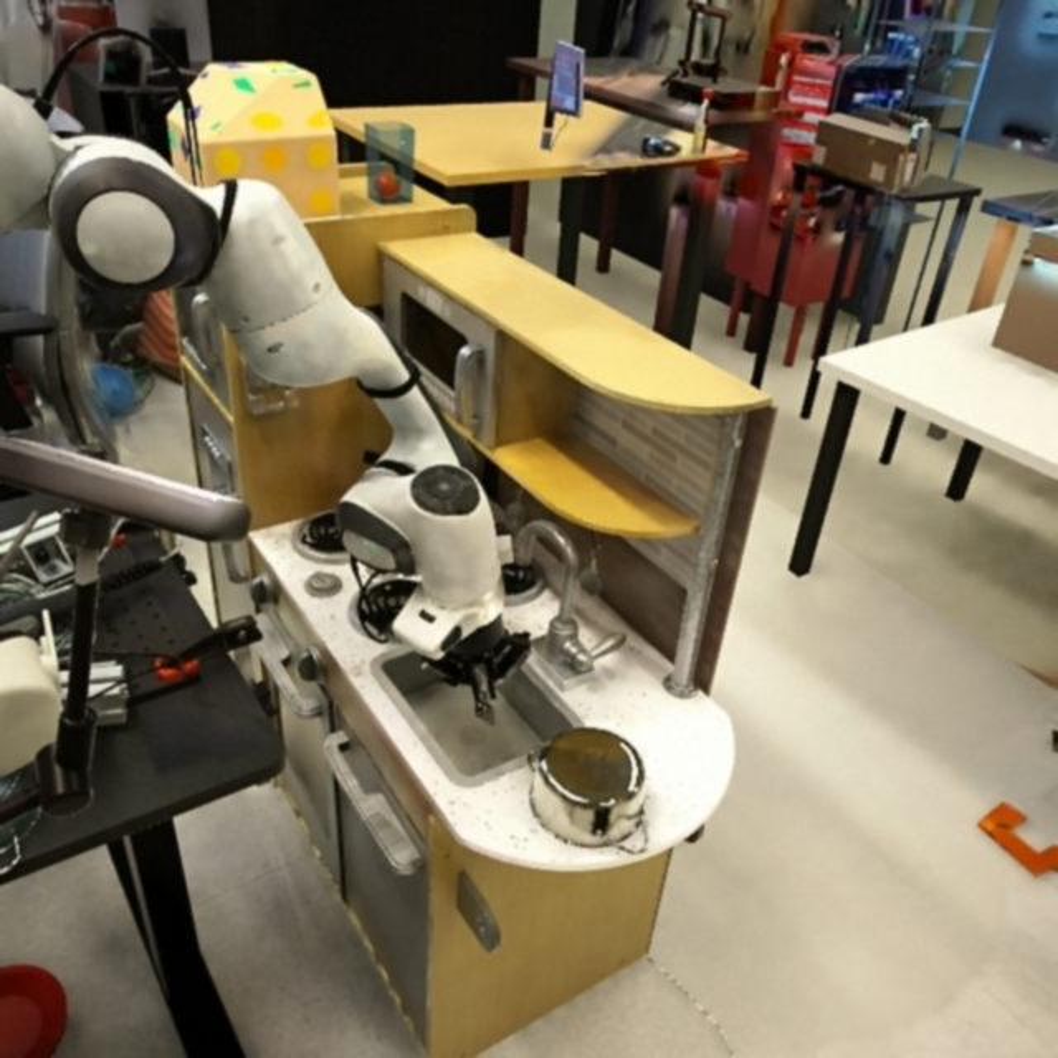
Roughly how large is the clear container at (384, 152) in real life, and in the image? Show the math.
Physical span ~ 12.4 cm
Edge pixels: (389, 121), (389, 204)
Span in pixels = 204 - 121 = 83 px
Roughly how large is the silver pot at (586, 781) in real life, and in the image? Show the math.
Physical span ~ 12.9 cm
Edge pixels: (585, 727), (590, 847)
Span in pixels = sqrt((590 - 585)**2 + (847 - 727)**2) = 120 px
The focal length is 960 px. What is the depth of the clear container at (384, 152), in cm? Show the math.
Distance = focal length * physical span / span in pixels = 960 * 12.4 / 83 = 143.4 cm
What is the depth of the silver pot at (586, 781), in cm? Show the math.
Distance = focal length * physical span / span in pixels = 960 * 12.9 / 120 = 103.2 cm
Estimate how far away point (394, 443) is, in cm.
106.5
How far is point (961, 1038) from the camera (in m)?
1.46
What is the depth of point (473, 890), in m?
1.10
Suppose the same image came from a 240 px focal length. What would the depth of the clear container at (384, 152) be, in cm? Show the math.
Distance = focal length * physical span / span in pixels = 240 * 12.4 / 83 = 35.9 cm
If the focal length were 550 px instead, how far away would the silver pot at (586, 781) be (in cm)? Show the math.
Distance = focal length * physical span / span in pixels = 550 * 12.9 / 120 = 59.1 cm
